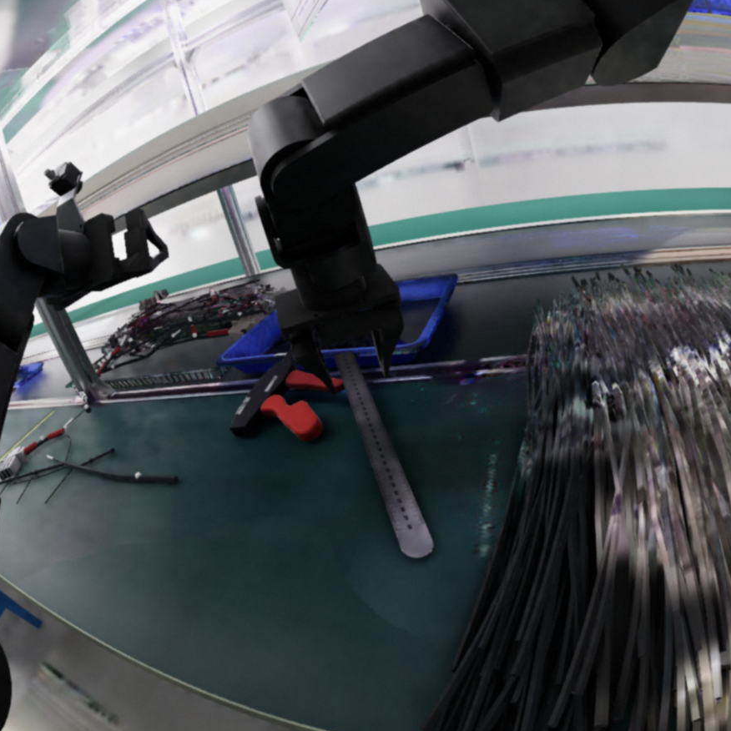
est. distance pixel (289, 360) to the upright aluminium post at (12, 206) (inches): 26.0
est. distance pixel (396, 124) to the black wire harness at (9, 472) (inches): 33.5
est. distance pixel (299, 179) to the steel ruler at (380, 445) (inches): 10.8
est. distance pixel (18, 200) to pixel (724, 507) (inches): 43.0
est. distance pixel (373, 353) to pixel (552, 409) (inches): 10.7
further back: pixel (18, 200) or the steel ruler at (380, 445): pixel (18, 200)
